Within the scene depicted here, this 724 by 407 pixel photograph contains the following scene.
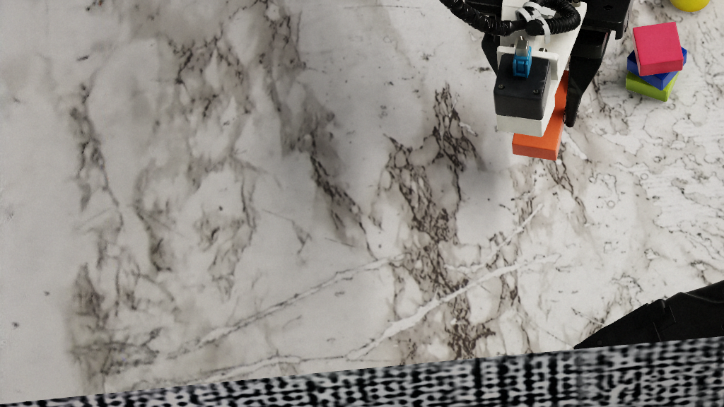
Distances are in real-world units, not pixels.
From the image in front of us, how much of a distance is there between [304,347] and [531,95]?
0.844 feet

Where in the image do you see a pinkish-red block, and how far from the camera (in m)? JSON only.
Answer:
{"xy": [650, 51], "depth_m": 1.621}

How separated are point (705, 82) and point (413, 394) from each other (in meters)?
1.078

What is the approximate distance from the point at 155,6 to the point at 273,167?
0.522ft

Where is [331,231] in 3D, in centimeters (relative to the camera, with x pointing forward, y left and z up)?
(162.8, 2.0, -1.9)

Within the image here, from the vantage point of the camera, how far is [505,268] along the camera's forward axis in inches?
63.20

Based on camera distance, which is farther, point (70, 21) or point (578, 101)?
point (70, 21)

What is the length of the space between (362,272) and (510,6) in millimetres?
222

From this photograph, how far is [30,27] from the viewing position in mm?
1721

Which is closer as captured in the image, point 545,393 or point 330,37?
point 545,393

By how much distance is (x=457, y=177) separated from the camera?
64.57 inches

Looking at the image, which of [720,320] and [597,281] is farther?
[597,281]

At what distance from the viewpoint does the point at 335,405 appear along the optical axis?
0.616m

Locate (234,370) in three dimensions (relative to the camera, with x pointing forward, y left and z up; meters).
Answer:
(1.585, 0.084, -0.109)

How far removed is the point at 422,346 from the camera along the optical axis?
158.3cm

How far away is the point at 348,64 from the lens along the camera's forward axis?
5.538 ft

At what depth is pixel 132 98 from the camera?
1.687 m

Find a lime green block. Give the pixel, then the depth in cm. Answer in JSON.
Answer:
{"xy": [633, 80], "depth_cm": 164.8}

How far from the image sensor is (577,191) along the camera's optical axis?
1628 mm
